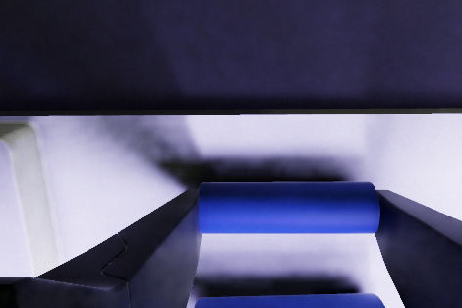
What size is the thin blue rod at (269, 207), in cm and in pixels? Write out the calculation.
True size ≈ 4.9 cm
Opposite edges: (198, 207), (379, 207)
Apparent size = 379 − 198 = 181 px
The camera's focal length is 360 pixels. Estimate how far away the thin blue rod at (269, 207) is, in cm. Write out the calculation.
Depth = focal length × true size ÷ apparent size = 360 × 4.9 ÷ 181 = 9.7 cm
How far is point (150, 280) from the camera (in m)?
0.064
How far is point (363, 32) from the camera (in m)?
0.105
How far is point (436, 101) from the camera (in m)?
0.111
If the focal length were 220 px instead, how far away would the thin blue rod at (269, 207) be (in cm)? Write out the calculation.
Depth = focal length × true size ÷ apparent size = 220 × 4.9 ÷ 181 = 6.0 cm
